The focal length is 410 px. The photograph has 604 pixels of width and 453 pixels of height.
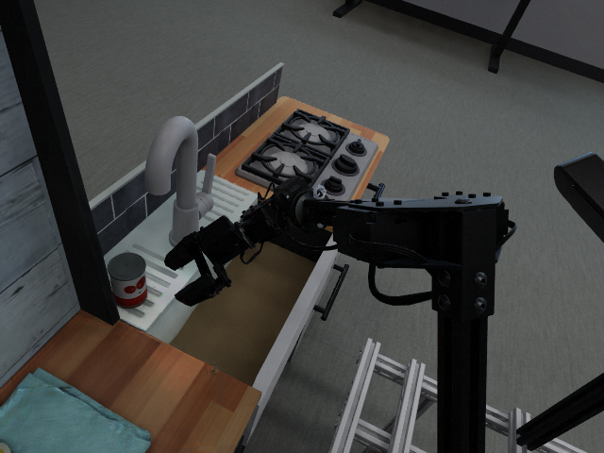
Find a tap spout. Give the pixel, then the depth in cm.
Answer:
(179, 138), 44.3 cm

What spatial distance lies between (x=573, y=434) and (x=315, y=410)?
71.8 centimetres

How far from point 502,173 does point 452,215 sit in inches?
81.79

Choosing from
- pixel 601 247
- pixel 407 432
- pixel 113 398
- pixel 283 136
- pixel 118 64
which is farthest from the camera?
pixel 118 64

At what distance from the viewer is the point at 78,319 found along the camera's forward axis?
1.635 ft

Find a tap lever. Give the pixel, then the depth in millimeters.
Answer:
[210,170], 600 millimeters

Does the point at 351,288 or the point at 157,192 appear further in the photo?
the point at 351,288

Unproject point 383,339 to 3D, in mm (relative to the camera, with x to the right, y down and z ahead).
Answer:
(240, 332, 1204)

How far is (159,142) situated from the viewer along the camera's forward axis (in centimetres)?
42.8

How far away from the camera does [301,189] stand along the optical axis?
433 mm

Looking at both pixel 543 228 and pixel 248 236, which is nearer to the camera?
pixel 248 236

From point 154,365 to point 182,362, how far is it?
3.2cm

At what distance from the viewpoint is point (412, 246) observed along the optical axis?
23.3 centimetres

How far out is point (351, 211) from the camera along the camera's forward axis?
0.784ft

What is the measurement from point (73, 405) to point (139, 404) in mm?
64

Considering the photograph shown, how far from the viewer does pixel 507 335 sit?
1.311m

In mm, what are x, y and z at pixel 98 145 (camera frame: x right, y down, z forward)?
(-776, -308, 1561)

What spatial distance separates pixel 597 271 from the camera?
1647mm

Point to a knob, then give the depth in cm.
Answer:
(343, 165), 81.2 cm

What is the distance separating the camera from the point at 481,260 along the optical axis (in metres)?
0.218
